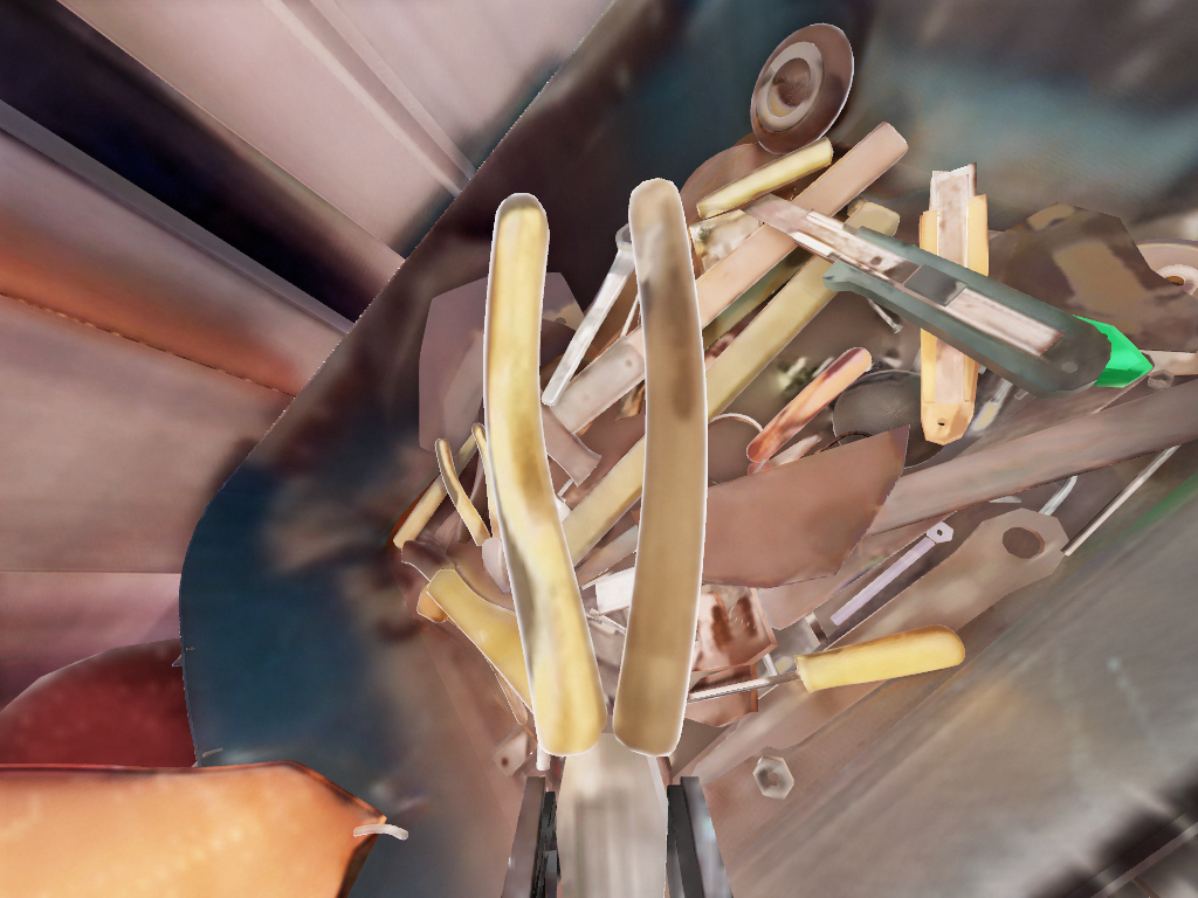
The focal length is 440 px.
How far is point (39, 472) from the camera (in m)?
0.267
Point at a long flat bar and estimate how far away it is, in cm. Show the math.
Pixel: (1060, 461)
Endpoints: (1022, 437), (1039, 486)
Span in the image = √((1039 − 1022)² + (486 − 437)²) = 52 px
True span ≈ 2.6 cm
Depth = focal length × true span ÷ span in the image = 440 × 2.6 ÷ 52 = 22.0 cm
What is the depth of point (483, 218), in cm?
28.0
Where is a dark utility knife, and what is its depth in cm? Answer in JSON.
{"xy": [914, 274], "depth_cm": 23.3}
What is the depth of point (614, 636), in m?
0.291
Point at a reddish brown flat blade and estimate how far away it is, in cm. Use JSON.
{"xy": [785, 502], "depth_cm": 24.3}
